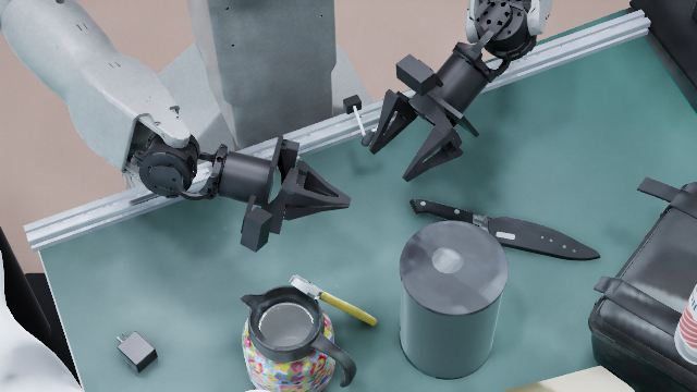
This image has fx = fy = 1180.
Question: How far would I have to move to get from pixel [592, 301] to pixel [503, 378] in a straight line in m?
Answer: 0.17

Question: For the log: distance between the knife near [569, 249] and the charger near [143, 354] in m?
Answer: 0.59

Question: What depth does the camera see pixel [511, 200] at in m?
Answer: 1.68

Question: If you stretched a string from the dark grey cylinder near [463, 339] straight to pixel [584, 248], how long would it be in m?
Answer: 0.29

